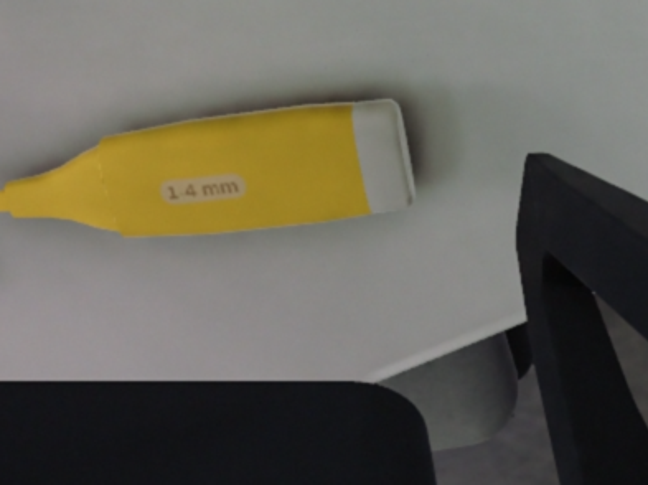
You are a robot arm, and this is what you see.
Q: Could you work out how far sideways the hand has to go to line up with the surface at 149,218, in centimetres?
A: 2.1cm left
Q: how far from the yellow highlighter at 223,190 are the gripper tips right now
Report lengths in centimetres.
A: about 12.6cm
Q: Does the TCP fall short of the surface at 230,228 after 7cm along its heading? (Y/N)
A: Y
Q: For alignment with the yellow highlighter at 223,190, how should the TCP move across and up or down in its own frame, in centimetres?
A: 0.4cm left, 7.0cm down
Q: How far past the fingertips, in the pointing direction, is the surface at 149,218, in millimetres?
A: about 108mm
